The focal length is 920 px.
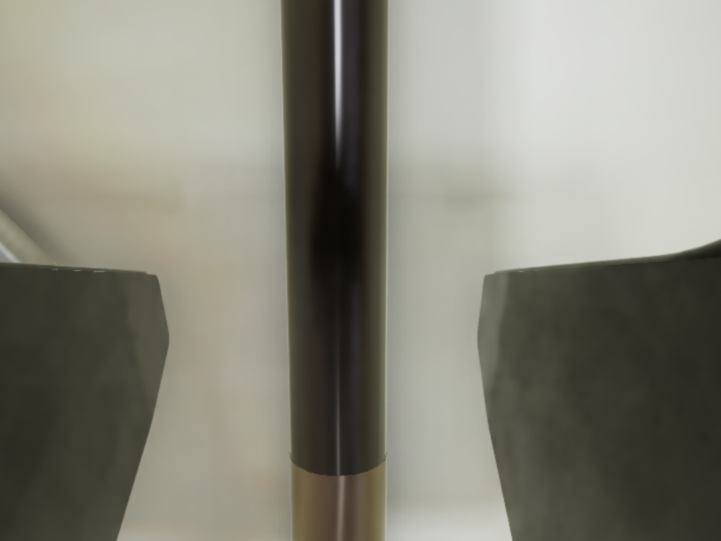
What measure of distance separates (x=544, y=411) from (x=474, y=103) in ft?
0.216

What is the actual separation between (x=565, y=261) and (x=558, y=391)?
0.069m

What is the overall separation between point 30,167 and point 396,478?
76 mm

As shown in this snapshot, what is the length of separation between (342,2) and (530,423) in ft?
0.198

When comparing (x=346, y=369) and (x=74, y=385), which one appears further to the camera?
(x=346, y=369)

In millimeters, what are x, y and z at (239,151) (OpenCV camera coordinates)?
(-18, -18, 137)

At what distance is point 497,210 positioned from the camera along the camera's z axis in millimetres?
140

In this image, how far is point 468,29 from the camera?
0.133 meters

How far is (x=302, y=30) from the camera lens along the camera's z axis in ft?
0.392

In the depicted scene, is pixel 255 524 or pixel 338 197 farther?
pixel 255 524

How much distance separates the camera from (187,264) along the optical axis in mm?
142

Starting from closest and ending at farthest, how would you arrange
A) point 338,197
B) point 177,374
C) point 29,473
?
1. point 29,473
2. point 338,197
3. point 177,374

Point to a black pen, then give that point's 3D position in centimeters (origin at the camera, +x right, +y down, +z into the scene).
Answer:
[330,213], at (-0.4, -0.8, 12.5)

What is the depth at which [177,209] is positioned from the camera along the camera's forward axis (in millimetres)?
140

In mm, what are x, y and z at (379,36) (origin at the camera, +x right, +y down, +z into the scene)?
(2, -31, 121)

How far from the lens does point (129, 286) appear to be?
10.0cm

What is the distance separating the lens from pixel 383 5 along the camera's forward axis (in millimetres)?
121

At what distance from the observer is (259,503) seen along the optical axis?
15.3cm
